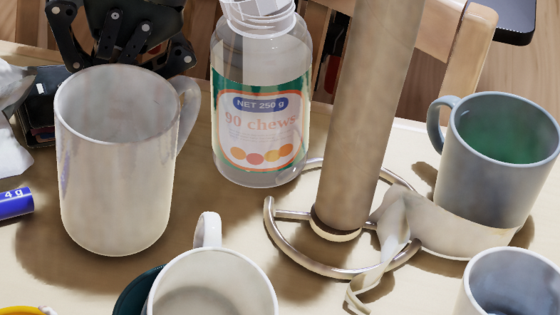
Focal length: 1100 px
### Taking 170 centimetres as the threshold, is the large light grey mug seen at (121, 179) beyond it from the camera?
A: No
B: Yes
A

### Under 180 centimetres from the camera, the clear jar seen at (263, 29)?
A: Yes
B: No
A

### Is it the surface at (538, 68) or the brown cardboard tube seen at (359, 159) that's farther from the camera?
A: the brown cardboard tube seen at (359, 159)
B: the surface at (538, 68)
B

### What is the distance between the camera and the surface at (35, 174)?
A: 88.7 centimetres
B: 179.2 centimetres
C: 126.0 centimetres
A

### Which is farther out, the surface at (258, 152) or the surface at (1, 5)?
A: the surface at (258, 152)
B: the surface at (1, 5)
B

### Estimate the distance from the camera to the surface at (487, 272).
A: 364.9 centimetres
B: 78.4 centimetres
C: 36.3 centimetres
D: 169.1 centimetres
B

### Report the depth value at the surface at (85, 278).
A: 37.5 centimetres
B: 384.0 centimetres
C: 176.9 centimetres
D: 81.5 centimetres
D

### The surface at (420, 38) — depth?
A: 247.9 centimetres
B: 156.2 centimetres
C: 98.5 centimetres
C

